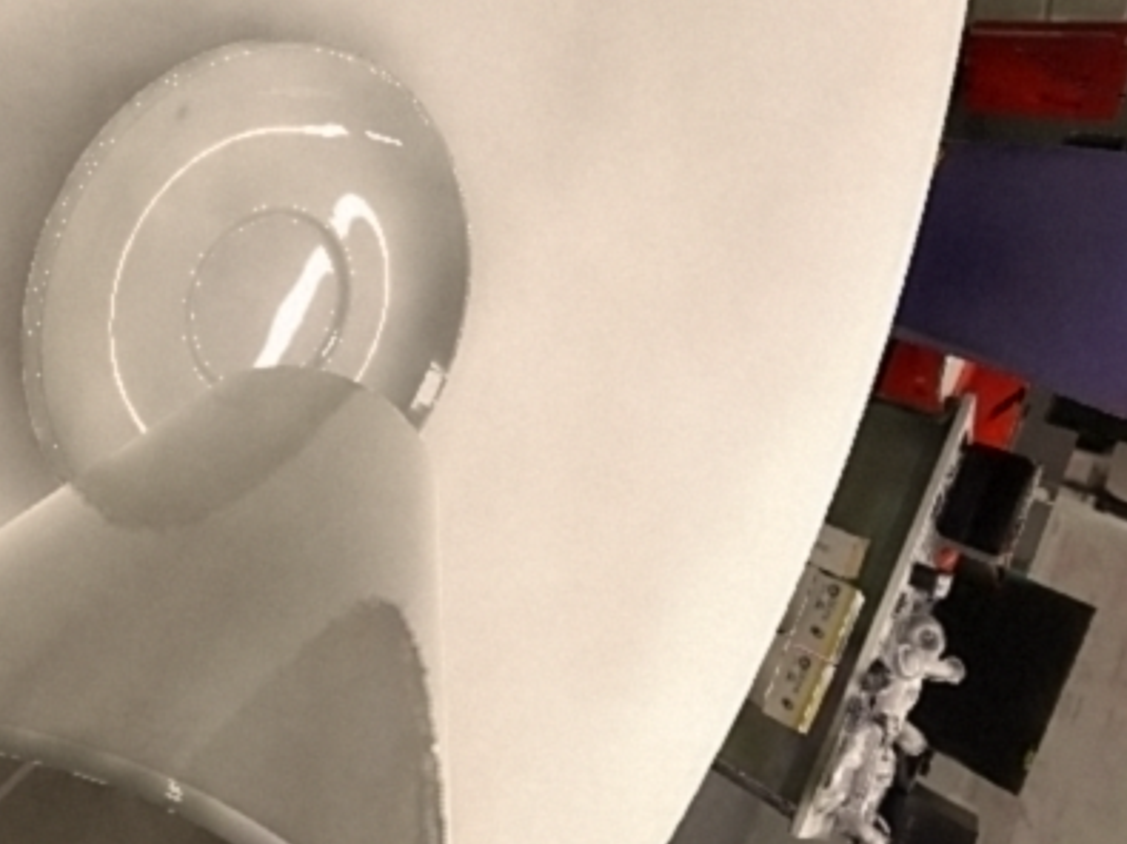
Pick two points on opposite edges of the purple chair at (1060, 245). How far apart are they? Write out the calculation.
Physical size ≈ 45.4 cm
Opposite edges: (1017, 378), (1093, 148)
Size in pixels = √((1093 − 1017)² + (378 − 148)²) = 242 px
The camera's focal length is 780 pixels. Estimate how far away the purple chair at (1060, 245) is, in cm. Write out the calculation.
Distance from the camera = focal length × physical size / size in pixels = 780 × 45.4 / 242 = 146.3 cm
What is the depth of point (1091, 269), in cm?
142.8
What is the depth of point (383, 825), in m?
0.076
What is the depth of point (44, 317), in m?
0.163
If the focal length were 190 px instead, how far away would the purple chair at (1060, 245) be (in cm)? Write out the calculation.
Distance from the camera = focal length × physical size / size in pixels = 190 × 45.4 / 242 = 35.6 cm
